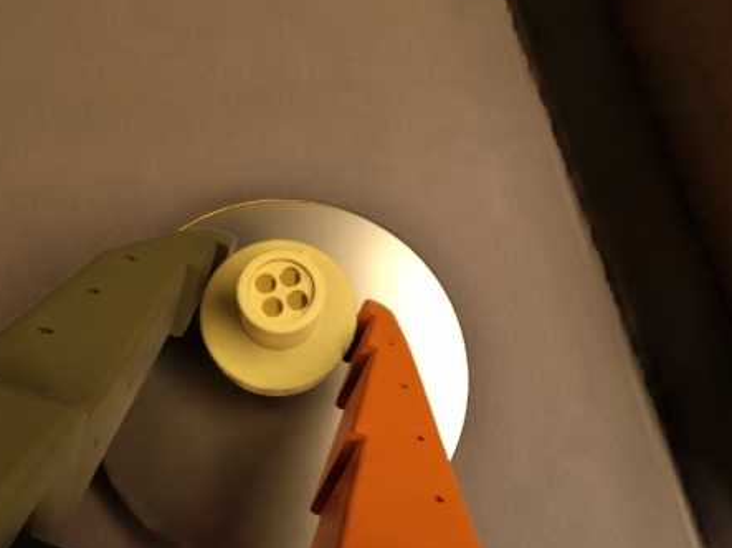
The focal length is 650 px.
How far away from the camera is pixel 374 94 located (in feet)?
0.537

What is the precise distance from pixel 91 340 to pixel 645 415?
128 mm

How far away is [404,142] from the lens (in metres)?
0.162

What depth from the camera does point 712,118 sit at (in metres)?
0.155

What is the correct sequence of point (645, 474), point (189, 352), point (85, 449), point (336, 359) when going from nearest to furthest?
1. point (85, 449)
2. point (336, 359)
3. point (189, 352)
4. point (645, 474)

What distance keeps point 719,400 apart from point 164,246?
138mm

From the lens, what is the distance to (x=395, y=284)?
5.31 inches

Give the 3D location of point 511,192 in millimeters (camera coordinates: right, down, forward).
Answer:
(37, -21, 163)

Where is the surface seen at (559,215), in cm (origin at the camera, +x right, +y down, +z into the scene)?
(5.0, -1.5, 16.3)

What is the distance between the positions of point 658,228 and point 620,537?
7.9 centimetres

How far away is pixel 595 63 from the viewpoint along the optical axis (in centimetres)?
17.7

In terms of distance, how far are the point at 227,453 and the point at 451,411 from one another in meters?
0.044

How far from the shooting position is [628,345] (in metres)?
0.158

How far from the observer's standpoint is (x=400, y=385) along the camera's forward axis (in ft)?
0.309

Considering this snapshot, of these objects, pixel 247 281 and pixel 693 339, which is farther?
pixel 693 339

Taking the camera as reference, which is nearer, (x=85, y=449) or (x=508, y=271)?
(x=85, y=449)

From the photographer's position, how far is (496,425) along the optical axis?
14.8cm

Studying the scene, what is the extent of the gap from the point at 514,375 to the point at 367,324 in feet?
0.185

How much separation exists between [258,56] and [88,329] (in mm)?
101

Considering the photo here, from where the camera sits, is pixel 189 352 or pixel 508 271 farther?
pixel 508 271

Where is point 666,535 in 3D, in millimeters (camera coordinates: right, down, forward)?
(71, 62, 147)

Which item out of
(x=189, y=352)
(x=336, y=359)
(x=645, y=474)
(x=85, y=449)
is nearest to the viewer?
(x=85, y=449)

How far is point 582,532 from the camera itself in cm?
14.5
